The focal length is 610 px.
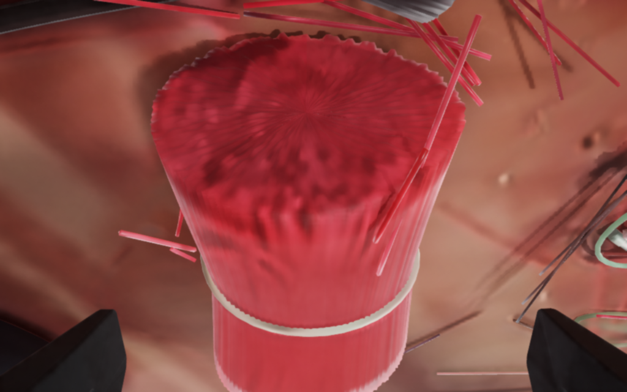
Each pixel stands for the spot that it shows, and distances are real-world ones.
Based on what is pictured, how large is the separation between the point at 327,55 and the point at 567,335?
66 millimetres

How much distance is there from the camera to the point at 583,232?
0.16m

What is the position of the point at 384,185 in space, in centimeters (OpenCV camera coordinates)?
(1.1, -0.2, 9.5)

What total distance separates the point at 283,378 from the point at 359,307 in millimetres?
37

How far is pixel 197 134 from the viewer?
10.6 centimetres

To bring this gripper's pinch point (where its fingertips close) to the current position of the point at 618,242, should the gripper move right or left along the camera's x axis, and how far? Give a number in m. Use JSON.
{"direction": "right", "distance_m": 0.084}

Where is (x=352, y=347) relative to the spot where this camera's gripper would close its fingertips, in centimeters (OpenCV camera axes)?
(0.7, 0.9, 2.6)

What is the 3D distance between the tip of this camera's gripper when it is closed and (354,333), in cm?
2.4

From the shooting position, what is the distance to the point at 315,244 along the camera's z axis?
0.10 meters

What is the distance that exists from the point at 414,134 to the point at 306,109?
2.0 cm

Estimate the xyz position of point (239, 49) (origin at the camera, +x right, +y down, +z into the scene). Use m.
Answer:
(-0.015, -0.029, 0.119)

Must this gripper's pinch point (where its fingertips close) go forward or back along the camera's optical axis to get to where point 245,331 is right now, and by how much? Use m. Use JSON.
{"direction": "forward", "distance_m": 0.024}

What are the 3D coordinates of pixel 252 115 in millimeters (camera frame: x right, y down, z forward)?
(-11, -14, 108)

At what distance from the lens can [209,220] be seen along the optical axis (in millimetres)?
105

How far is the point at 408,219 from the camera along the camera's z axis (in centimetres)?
10.7

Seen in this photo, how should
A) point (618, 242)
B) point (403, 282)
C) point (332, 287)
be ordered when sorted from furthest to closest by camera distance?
point (618, 242)
point (403, 282)
point (332, 287)

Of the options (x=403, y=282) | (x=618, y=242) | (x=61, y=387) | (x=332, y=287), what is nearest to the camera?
(x=61, y=387)

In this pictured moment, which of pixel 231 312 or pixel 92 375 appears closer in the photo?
pixel 92 375

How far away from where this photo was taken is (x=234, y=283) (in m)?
0.12

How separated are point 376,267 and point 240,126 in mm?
36

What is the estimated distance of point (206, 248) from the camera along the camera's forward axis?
118mm

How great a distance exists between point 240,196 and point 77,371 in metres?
0.04

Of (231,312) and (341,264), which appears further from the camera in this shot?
(231,312)

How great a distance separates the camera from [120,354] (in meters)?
0.12

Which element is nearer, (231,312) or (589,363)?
(589,363)

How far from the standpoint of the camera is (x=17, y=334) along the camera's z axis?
21.8cm

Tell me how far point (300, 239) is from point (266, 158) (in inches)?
0.58
